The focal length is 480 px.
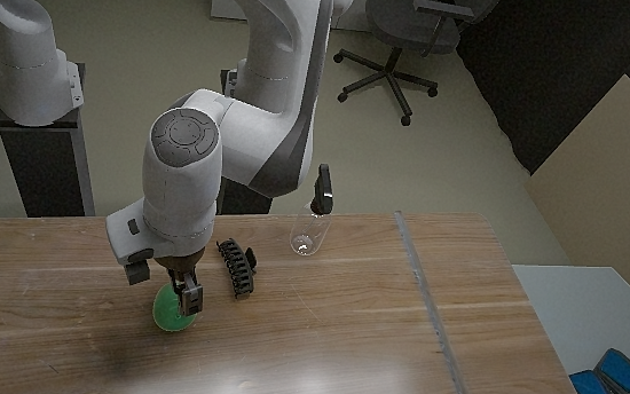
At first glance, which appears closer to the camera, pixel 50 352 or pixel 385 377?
pixel 50 352

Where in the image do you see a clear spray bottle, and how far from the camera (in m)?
[306, 234], 0.882 m

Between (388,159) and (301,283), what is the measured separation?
165.2 centimetres

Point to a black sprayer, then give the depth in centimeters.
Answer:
(325, 205), 81.5 centimeters

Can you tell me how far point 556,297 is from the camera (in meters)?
1.824

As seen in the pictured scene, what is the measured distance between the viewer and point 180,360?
0.764 metres

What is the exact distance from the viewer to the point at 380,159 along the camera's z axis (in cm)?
245.7

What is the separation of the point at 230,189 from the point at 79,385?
2.130 ft

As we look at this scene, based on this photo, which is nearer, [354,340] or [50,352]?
[50,352]

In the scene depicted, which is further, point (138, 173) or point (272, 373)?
point (138, 173)

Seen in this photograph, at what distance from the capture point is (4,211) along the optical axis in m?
1.751

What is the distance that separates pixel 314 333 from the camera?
0.853m

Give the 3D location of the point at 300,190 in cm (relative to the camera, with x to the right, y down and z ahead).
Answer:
(-6.9, -3.0, 219.8)

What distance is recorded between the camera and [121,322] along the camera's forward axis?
773 millimetres

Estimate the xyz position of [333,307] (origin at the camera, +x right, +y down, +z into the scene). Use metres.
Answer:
(0.032, 0.199, 0.894)

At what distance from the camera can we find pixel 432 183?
2442mm

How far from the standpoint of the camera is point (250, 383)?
0.773 m

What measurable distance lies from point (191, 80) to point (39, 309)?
6.281 ft

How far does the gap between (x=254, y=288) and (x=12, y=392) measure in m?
0.403
